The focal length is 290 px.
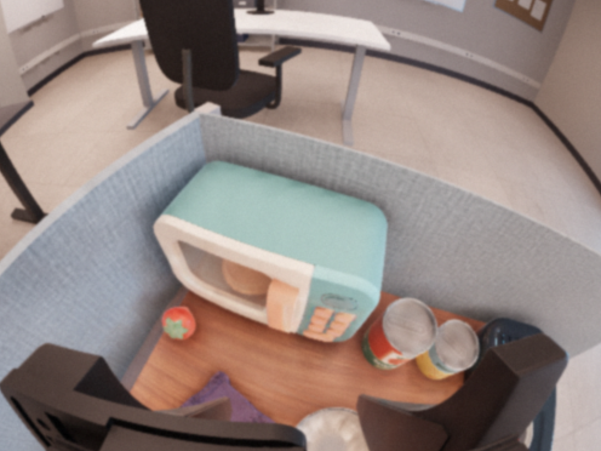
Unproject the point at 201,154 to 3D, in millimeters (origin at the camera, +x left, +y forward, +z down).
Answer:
(117, 321, -84)

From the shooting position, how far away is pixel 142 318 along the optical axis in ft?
1.159

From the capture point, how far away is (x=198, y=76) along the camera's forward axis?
103.7 cm

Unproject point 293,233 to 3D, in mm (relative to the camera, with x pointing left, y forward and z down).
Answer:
(6, 251, 7)

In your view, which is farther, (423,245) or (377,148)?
(377,148)

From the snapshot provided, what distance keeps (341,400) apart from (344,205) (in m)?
0.225

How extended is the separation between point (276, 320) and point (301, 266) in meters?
0.081

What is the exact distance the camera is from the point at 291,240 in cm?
24.6

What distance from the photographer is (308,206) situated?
272 mm

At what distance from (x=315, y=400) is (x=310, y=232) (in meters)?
0.201

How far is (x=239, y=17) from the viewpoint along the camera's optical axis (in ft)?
4.783

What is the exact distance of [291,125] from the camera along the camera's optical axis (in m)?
1.946

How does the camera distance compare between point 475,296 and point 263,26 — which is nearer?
point 475,296

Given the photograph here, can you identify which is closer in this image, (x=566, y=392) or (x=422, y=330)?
(x=422, y=330)

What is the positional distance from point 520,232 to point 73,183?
2.087 metres

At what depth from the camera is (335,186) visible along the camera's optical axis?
0.294 meters

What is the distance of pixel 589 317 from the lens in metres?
0.277
